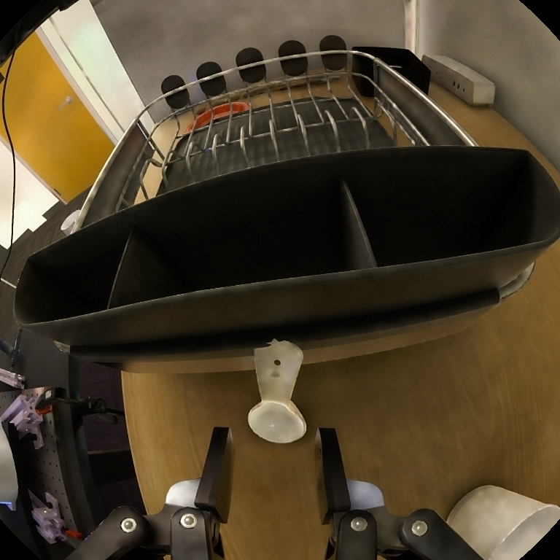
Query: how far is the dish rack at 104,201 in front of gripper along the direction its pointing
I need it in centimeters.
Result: Roughly 15.6 centimeters
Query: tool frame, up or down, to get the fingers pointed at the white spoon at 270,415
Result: Down
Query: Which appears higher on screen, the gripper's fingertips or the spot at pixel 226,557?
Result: The gripper's fingertips
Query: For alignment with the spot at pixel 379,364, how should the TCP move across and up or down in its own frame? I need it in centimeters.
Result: 8.3 centimeters right, 3.3 centimeters down
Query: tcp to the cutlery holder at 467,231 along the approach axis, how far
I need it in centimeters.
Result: Roughly 5.6 centimeters
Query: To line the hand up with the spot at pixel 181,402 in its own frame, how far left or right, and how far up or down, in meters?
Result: 0.091 meters left, 0.081 meters down
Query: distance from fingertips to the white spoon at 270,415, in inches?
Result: Roughly 3.6 inches
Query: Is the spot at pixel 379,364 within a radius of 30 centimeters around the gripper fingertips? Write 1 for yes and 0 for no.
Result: 1
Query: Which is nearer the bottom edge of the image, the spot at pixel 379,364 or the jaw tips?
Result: The jaw tips
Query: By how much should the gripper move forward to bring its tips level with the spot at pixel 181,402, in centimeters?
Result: Roughly 9.2 centimeters
